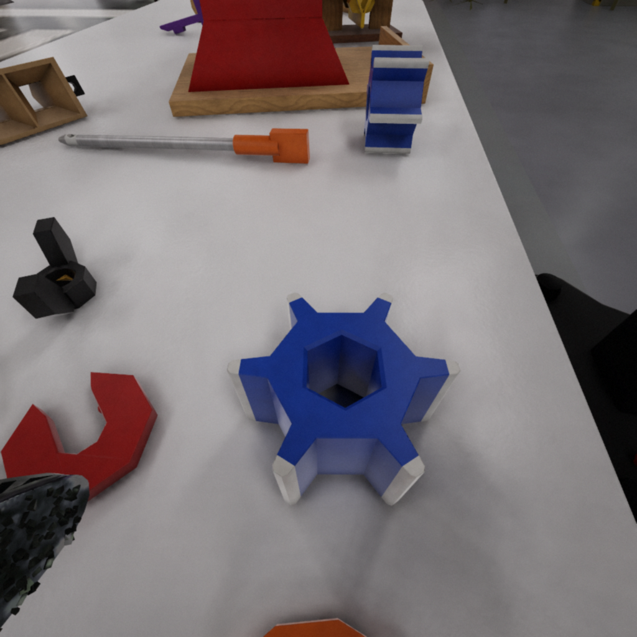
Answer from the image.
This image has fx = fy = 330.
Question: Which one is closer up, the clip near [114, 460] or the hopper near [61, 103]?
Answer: The clip.

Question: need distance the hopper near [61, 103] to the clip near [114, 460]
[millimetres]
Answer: 363 mm.

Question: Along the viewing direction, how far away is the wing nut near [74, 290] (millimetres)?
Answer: 160 mm.

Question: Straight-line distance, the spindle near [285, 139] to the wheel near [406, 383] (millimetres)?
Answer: 220 mm.

